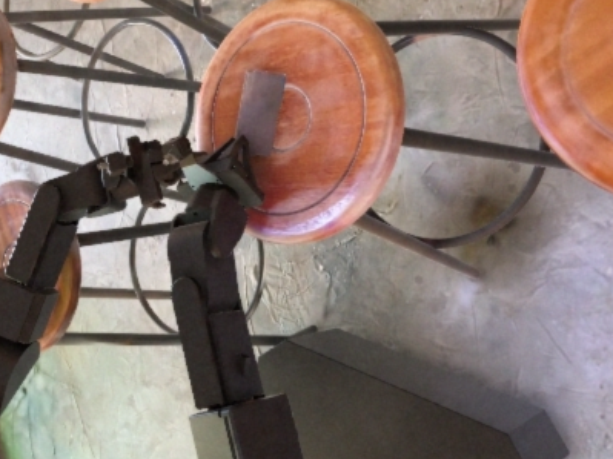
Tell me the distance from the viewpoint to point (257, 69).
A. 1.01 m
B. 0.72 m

A. 1.01 m

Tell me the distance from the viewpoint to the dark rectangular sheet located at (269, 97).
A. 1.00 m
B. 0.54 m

A. 1.00 m

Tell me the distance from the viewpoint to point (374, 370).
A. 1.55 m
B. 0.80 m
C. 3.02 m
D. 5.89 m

A. 1.55 m

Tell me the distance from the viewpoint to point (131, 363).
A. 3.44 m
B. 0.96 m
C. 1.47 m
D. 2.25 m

D. 2.25 m

